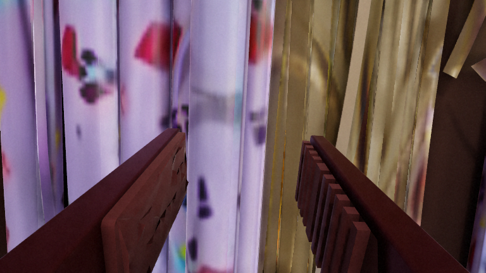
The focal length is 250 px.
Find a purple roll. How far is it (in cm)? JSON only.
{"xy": [224, 170], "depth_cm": 11.5}
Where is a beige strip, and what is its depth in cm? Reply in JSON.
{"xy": [480, 7], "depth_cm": 15.3}
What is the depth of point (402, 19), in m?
0.153
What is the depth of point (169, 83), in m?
0.141
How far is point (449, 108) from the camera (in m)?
0.169
